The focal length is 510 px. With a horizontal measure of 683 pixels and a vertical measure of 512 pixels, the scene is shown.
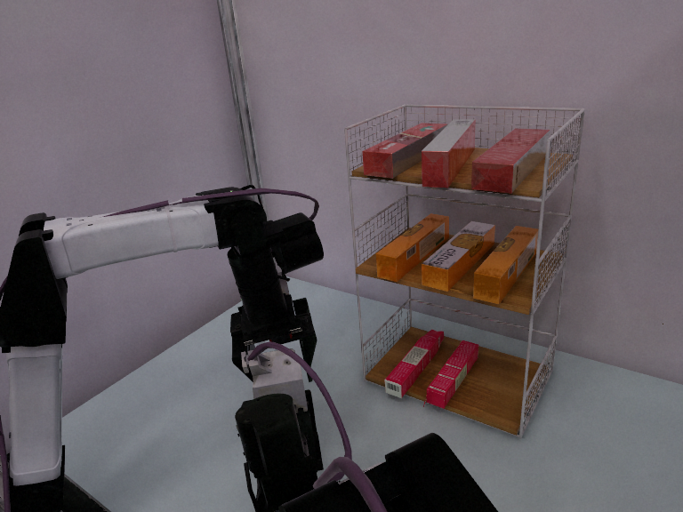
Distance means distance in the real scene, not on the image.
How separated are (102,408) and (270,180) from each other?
2.130ft

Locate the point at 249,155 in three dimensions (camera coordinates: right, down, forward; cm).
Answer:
(-23.0, -25.2, 126.0)

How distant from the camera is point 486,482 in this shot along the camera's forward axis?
29.57 inches

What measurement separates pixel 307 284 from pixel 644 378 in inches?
30.99

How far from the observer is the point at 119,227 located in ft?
1.862

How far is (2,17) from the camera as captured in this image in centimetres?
80.3

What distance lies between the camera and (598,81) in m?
0.789

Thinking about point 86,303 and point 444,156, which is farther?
point 86,303

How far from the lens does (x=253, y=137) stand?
4.118 ft

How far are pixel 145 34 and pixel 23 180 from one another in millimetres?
371

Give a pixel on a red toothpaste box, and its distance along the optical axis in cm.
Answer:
(499, 163), 64.2 cm

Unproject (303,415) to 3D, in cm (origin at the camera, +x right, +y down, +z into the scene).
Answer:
(-4.4, 18.7, 59.1)

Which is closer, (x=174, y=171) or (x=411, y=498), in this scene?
(x=411, y=498)

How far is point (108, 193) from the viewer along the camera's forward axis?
100.5 centimetres

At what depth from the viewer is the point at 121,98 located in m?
0.989

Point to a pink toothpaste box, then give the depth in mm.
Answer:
[448, 372], 911 mm

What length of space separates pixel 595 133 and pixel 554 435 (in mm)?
494

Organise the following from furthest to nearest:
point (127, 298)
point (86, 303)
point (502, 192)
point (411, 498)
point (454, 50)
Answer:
point (127, 298), point (86, 303), point (454, 50), point (502, 192), point (411, 498)

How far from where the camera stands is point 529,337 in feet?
2.404

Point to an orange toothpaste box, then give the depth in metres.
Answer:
(495,273), 0.719 metres
